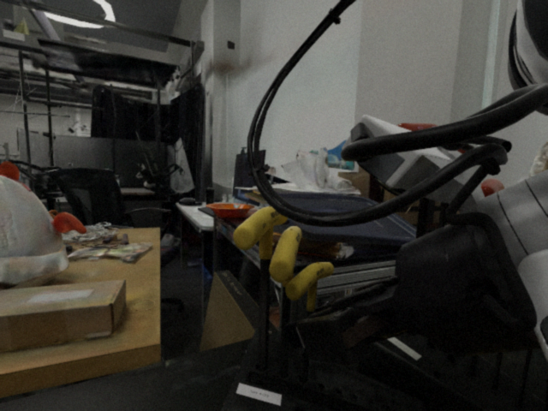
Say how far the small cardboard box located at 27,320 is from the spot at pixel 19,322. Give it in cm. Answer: 0.8 cm.
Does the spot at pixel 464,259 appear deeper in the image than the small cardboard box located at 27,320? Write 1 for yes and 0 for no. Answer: 0
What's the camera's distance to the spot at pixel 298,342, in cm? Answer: 24.3 cm.
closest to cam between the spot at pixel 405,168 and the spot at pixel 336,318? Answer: The spot at pixel 405,168.
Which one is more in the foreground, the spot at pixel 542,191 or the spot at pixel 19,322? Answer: The spot at pixel 542,191.
